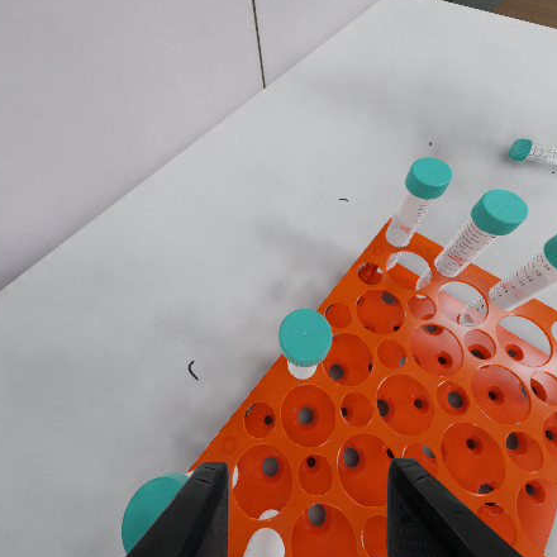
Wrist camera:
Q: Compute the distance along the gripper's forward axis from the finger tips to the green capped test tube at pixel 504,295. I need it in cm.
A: 11.0 centimeters
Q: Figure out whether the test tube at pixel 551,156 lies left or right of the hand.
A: right
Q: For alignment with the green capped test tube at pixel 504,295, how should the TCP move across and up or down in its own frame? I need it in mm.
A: 122 millimeters to the right, then 24 millimeters up
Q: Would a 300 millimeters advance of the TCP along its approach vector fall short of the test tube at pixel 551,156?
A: no
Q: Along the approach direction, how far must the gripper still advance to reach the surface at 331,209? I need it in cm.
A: 23.5 centimeters
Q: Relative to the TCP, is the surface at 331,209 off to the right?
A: yes
